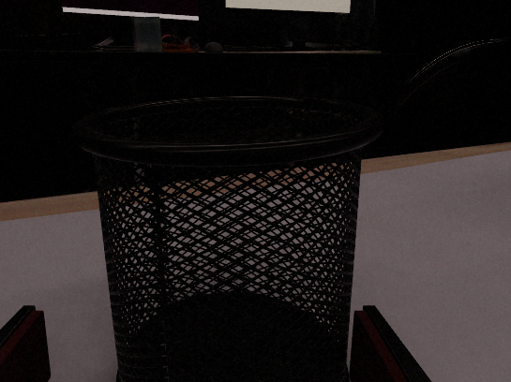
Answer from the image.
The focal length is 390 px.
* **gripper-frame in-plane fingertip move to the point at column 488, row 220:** right by 7.8 in, then down by 0.9 in
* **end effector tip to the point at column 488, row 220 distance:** 10.1 in
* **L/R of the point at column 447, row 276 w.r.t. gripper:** right
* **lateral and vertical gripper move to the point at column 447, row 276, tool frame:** right by 5.1 in, then down by 1.1 in
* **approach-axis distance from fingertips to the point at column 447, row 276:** 3.6 in
